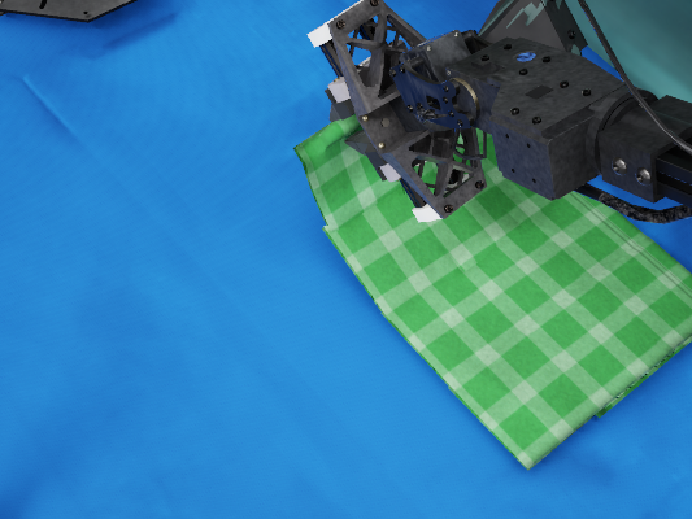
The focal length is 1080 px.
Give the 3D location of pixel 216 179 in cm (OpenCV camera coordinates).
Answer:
(-11.0, -6.7, 90.9)

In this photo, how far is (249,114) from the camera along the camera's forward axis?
95.0cm

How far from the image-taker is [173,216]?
88.6cm

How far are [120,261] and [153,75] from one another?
7.91 inches

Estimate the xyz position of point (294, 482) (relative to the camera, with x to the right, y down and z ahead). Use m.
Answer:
(-0.037, 0.158, 0.763)

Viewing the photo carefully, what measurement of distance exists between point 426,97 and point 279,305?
0.274m

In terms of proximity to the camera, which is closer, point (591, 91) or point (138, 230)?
point (591, 91)

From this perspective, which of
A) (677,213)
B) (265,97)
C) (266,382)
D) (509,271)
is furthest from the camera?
(265,97)

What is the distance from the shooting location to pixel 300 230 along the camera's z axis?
88.3cm

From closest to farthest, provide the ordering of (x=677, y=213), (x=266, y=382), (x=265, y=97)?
(x=677, y=213) < (x=266, y=382) < (x=265, y=97)

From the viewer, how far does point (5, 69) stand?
960 millimetres

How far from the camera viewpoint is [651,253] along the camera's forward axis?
2.854 ft

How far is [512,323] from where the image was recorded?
83.1 cm

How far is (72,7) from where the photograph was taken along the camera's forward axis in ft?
3.154

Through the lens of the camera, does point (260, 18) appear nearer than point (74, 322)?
No

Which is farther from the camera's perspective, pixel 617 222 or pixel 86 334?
pixel 617 222

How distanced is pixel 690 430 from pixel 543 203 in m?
0.219

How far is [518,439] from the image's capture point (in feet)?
2.553

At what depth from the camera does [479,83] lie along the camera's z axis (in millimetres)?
574

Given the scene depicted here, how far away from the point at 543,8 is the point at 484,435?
30.8cm

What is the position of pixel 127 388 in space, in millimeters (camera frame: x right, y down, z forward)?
(-162, 96, 797)

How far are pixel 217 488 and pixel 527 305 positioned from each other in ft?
0.906

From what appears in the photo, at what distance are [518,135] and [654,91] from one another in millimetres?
504
